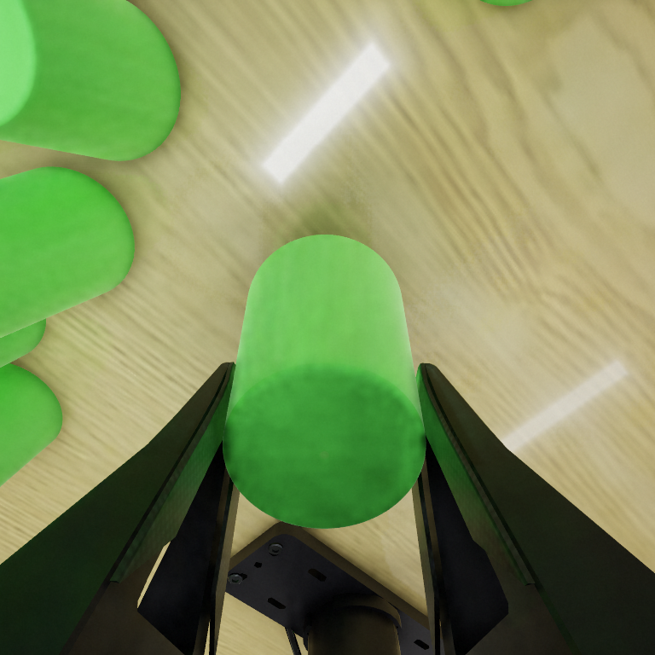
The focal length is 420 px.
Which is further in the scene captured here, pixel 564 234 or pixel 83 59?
pixel 564 234

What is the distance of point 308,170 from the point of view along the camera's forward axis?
190 mm

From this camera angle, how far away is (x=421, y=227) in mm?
201

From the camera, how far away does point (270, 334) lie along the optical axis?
96mm

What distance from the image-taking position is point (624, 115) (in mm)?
184

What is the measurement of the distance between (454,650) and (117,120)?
0.175m

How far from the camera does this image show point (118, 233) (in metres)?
0.187

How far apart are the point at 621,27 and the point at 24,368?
0.323m

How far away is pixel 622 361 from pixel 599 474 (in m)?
0.082

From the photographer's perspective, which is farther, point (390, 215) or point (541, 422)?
point (541, 422)

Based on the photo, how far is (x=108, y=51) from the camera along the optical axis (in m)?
0.126

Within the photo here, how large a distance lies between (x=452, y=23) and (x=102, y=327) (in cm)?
21.3

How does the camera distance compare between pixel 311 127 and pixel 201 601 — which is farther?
pixel 311 127

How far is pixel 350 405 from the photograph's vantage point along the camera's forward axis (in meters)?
0.083

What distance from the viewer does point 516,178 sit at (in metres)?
0.193

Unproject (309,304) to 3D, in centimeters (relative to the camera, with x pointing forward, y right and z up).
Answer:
(10.3, -0.4, 0.6)

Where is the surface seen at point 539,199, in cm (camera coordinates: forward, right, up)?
(19.7, 10.0, 6.0)
